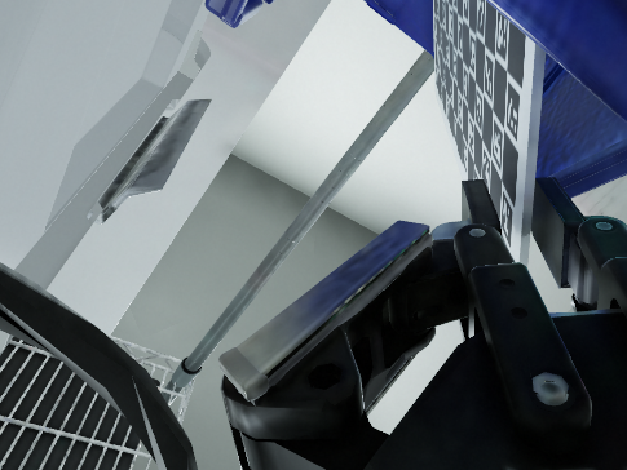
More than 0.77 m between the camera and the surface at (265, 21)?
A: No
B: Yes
B

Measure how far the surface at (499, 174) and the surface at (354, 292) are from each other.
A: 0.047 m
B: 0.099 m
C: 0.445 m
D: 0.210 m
B

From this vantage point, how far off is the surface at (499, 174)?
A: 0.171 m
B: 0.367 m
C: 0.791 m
A

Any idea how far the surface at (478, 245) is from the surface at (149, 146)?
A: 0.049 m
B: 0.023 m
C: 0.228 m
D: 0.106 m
C

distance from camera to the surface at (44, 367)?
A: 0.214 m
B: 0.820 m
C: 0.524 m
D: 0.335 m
B

